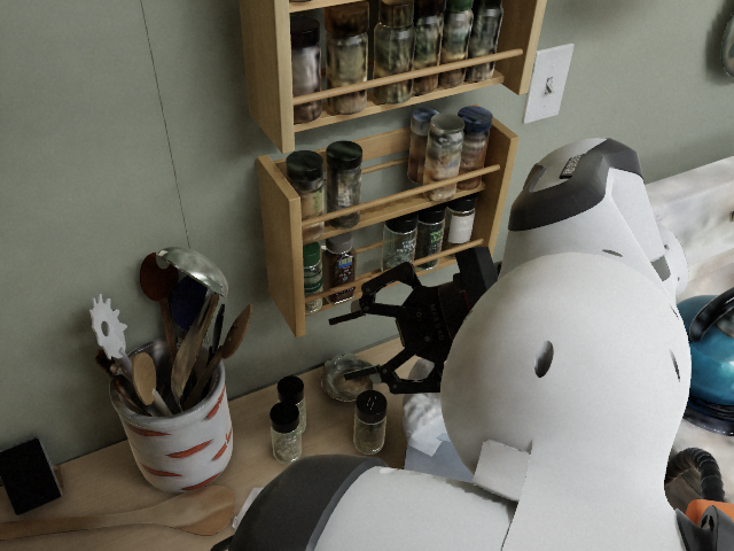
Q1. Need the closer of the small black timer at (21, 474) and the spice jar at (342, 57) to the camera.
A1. The spice jar.

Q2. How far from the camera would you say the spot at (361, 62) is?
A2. 0.691m.

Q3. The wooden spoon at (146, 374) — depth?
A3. 0.779m.

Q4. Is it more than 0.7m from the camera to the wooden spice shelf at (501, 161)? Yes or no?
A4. Yes.

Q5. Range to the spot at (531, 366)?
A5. 0.246m.

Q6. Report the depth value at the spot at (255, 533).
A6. 0.246m.

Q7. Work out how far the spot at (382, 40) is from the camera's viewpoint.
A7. 0.700m.

